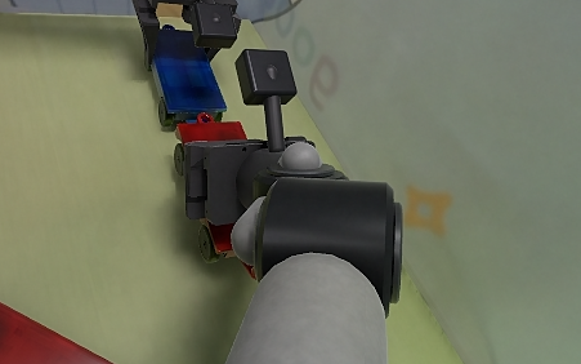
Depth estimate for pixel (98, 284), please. It's roughly 14.7 inches from the lens.
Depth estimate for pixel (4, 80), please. It's roughly 18.0 inches from the lens.
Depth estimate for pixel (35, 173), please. It's roughly 16.1 inches from the lens.
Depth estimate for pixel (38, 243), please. It's roughly 14.7 inches from the lens.
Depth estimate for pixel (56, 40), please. It's roughly 20.6 inches from the lens.
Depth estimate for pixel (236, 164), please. It's roughly 13.6 inches from the lens.
